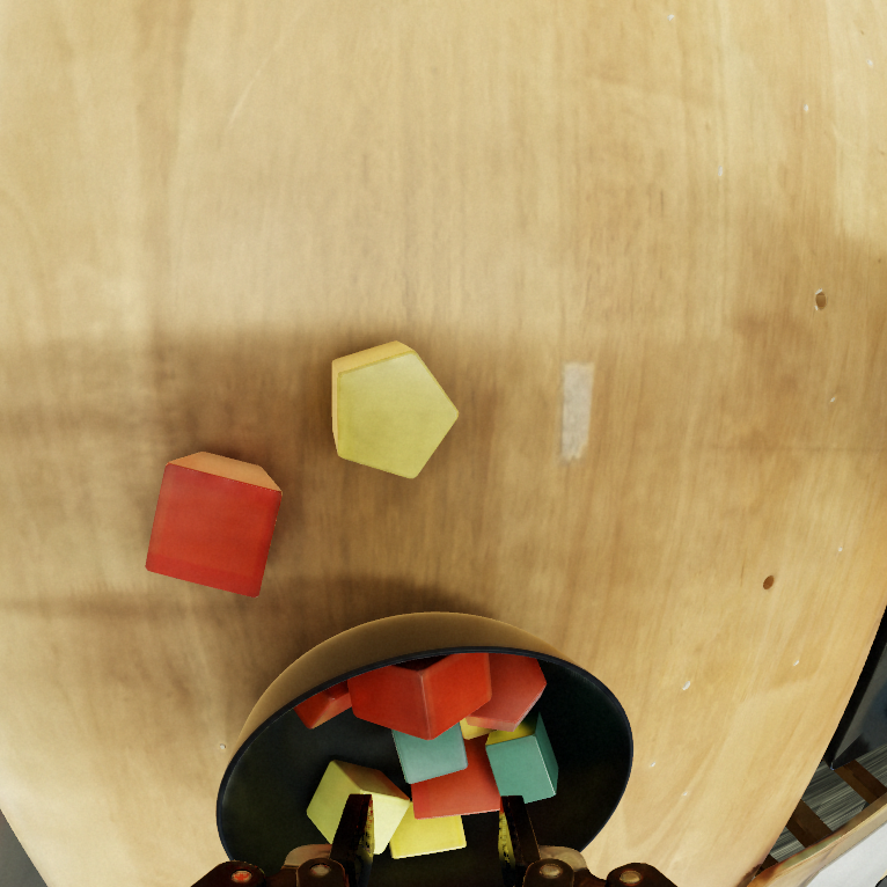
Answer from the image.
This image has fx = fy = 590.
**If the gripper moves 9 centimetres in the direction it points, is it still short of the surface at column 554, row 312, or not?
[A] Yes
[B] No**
[B] No

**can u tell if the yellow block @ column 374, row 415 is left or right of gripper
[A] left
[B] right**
[A] left

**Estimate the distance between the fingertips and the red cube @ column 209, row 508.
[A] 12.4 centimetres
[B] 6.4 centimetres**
[A] 12.4 centimetres

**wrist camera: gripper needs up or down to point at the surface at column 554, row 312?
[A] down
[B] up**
[B] up

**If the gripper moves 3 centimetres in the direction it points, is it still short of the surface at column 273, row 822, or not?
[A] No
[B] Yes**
[B] Yes

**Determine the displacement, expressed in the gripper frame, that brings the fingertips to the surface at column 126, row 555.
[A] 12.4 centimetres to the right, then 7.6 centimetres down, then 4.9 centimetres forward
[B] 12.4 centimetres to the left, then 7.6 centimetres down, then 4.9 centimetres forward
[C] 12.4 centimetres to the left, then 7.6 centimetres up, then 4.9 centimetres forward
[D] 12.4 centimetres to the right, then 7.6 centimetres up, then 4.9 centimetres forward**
[C] 12.4 centimetres to the left, then 7.6 centimetres up, then 4.9 centimetres forward

